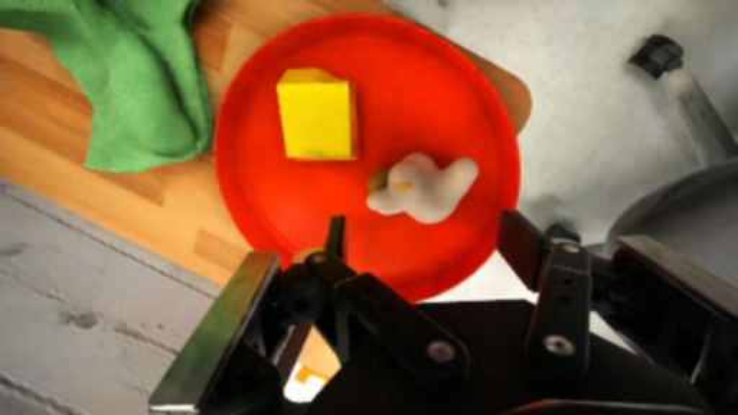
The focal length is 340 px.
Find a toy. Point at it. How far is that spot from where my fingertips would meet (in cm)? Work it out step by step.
Where the fingertips would meet: pixel (420, 222), depth ≈ 17.3 cm
Toy: pixel (407, 186), depth ≈ 18.1 cm
Ahead = object depth − fingertip depth = 18.1 − 17.3 = 0.8 cm
Right of the fingertips ≈ -0.6 cm
Down from the fingertips ≈ -1.9 cm
Distance = √(ahead² + right² + down²) = √(0.8² + (-0.6)² + (-1.9)²) = 2.1 cm
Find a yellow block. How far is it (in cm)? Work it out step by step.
Pixel: (309, 117)
Edge pixels: (315, 68), (320, 159)
Size in the image = √((320 − 315)² + (159 − 68)²) = 91 px
Actual size ≈ 5.1 cm
Distance = focal length × actual size / size in the image = 340 × 5.1 / 91 = 19.1 cm
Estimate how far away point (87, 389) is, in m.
0.204
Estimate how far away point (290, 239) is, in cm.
25.6
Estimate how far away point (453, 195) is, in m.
0.184
